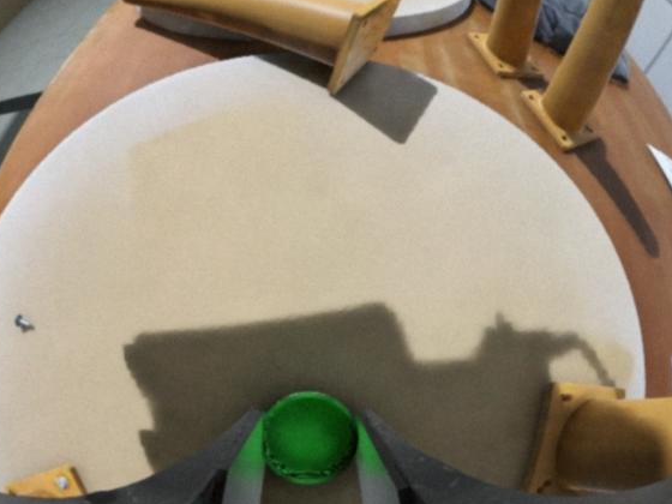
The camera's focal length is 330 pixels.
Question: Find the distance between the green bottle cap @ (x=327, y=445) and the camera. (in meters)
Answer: 0.108

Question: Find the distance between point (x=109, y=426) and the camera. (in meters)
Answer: 0.111

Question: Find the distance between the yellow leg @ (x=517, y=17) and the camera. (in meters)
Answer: 0.189

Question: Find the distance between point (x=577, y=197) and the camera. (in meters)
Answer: 0.174

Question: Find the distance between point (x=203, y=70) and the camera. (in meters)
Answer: 0.190

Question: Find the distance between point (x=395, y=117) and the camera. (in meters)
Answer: 0.183

